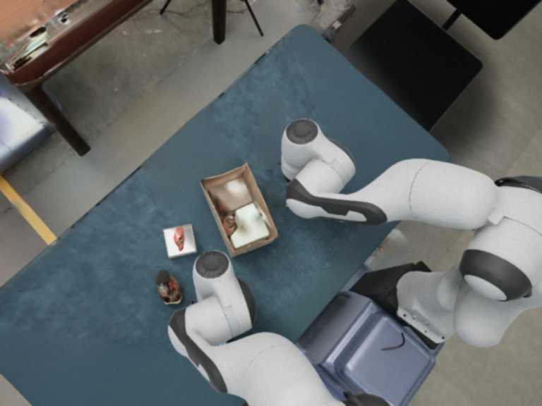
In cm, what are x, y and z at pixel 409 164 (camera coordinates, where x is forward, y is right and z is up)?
(72.9, 24.3, 6.8)

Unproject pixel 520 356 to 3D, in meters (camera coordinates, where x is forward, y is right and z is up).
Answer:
(2.060, 1.238, -0.762)

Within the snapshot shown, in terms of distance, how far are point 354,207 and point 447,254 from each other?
1582mm

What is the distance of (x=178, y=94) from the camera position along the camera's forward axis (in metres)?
2.16

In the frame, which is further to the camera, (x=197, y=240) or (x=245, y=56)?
(x=245, y=56)

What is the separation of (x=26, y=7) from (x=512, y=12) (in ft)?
5.87

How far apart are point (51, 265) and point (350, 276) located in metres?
0.88

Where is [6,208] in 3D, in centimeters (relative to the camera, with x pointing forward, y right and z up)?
(191.6, -121.9, -2.8)

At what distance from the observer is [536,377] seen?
204.5 centimetres

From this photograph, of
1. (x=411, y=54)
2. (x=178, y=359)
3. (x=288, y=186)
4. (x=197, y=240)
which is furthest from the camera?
(x=411, y=54)

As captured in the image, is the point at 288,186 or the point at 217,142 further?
the point at 217,142

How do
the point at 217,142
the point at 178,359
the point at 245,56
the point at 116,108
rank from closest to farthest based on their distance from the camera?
the point at 178,359 → the point at 217,142 → the point at 116,108 → the point at 245,56

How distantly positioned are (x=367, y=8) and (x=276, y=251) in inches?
72.26

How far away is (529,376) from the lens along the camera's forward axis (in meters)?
2.04

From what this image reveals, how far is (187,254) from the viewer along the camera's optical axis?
123.5 cm

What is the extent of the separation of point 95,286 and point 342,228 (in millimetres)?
754

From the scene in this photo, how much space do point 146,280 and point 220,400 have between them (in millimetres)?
395

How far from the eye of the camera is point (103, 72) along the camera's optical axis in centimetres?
213.6

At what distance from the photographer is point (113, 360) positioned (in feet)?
3.74

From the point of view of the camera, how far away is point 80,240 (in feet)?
3.95

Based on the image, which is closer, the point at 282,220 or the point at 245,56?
the point at 282,220

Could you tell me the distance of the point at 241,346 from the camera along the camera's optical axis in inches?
26.05

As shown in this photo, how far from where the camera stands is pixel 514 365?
2045 millimetres
